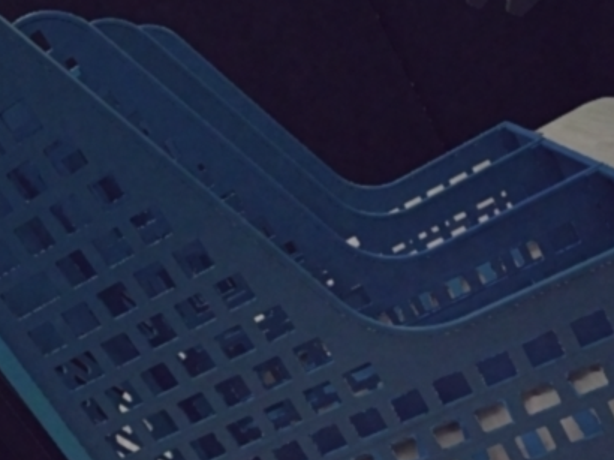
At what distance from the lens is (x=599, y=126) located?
25.05 inches

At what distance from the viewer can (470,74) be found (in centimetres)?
177.1

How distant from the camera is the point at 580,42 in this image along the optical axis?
1784 millimetres

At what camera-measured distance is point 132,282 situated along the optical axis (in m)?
0.230

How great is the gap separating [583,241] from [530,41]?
1.592 m

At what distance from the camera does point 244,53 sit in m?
1.636

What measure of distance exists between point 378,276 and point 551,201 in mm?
86

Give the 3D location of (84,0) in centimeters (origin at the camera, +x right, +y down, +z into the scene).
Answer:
(-56.0, -57.5, 157.2)

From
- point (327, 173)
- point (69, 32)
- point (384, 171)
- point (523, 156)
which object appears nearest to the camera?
point (69, 32)

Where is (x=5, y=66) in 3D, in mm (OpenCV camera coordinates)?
(-103, -56, 210)

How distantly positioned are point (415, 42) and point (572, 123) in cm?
112.9

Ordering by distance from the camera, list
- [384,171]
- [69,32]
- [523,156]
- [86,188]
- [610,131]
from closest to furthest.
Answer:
[86,188] → [69,32] → [523,156] → [610,131] → [384,171]

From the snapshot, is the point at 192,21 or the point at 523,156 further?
the point at 192,21

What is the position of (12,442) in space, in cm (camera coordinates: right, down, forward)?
(-76.9, 55.5, 155.4)

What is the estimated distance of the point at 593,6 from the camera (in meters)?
1.756

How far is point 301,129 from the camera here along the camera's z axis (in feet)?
5.588

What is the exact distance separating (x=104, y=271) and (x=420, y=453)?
180 millimetres

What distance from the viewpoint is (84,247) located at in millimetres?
227

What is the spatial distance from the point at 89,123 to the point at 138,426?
0.401 ft

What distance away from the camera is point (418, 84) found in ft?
5.818

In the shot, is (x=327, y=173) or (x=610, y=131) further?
(x=610, y=131)

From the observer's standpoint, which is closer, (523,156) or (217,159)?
(217,159)

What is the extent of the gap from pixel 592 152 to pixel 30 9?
4.628 ft
